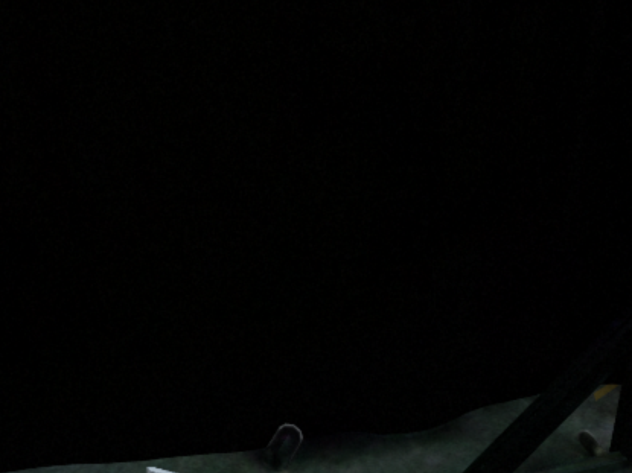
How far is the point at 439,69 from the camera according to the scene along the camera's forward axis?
128.8 centimetres

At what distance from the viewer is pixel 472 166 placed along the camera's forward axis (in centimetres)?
138.7

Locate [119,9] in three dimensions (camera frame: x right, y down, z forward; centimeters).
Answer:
(-25.5, -29.3, 116.7)

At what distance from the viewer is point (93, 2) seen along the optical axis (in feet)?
3.78

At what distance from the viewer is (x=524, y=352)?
155.8 centimetres

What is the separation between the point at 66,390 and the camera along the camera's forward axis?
4.474 feet

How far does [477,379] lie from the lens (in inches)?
60.65

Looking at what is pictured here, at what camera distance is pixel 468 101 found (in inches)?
52.89

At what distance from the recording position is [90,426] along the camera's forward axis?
4.550 feet

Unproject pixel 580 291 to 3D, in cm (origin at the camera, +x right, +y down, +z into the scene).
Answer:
(47.2, 10.0, 157.0)

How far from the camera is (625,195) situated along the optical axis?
1521 millimetres

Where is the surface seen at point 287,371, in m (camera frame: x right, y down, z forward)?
(-0.047, 0.223, 1.431)

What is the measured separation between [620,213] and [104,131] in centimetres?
88.1
